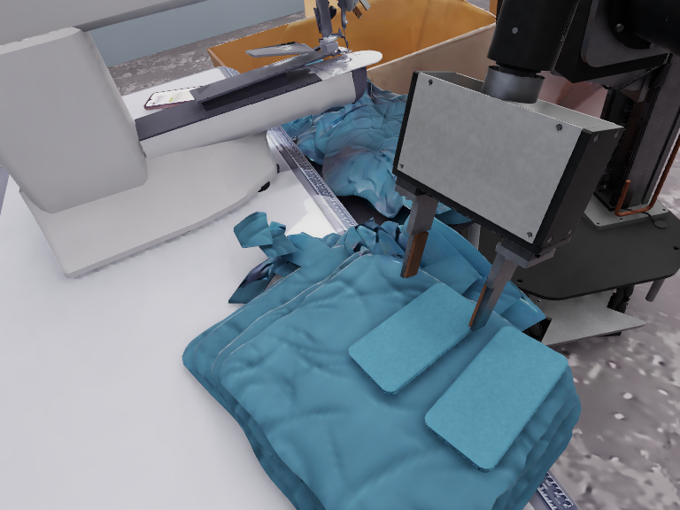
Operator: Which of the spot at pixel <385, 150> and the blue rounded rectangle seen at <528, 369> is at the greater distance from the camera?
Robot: The spot at pixel <385, 150>
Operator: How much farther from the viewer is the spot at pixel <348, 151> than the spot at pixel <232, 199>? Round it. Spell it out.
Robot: Fourteen centimetres
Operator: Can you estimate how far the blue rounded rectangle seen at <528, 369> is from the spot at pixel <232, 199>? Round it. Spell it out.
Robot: Forty-nine centimetres
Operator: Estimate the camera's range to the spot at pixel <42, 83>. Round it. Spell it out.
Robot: Fifty-three centimetres
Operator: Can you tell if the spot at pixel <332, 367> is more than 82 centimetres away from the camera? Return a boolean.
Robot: False
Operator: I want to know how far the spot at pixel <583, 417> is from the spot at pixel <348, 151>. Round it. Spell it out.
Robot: Ninety centimetres
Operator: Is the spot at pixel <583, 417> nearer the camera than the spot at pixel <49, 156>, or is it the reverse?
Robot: The spot at pixel <49, 156>
